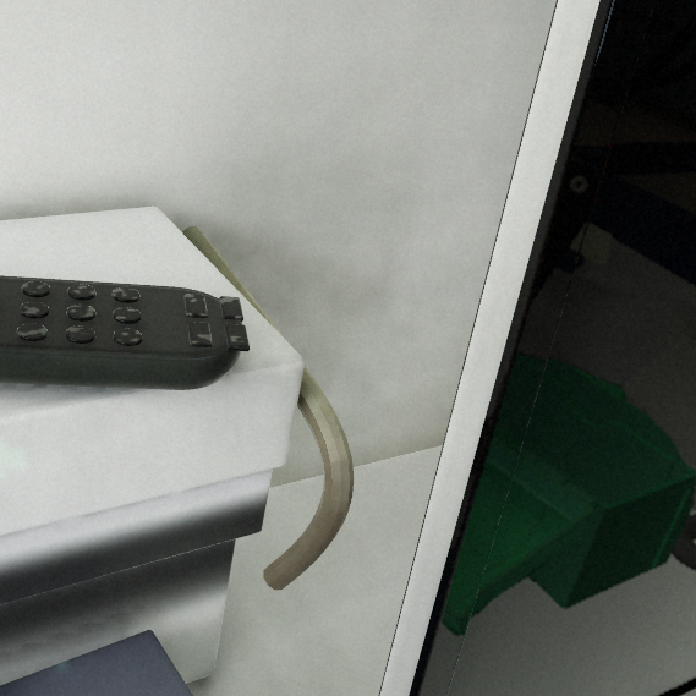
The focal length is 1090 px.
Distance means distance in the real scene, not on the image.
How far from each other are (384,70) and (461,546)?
244mm

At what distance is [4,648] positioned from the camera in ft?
1.092

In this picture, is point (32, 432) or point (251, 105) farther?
point (251, 105)

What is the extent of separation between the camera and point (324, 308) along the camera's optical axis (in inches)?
18.95

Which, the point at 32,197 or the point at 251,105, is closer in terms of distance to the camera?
the point at 32,197

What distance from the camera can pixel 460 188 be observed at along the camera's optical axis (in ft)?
1.611

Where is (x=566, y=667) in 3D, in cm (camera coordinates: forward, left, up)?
(30.3, -6.0, -8.8)

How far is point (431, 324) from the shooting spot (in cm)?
52.9

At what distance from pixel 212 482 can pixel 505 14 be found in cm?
24.1

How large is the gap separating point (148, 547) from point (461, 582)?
12.0 centimetres

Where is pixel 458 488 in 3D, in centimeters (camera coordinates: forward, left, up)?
(23.6, -2.4, -3.0)

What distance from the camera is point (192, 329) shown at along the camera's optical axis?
293 millimetres

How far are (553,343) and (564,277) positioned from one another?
0.017 metres

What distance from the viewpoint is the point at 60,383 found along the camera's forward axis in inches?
11.09

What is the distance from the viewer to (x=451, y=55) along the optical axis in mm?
446

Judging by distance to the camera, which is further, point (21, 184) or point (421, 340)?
point (421, 340)

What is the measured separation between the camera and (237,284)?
372 millimetres

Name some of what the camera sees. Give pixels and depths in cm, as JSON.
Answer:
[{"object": "black remote", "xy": [138, 328], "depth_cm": 29.0}]
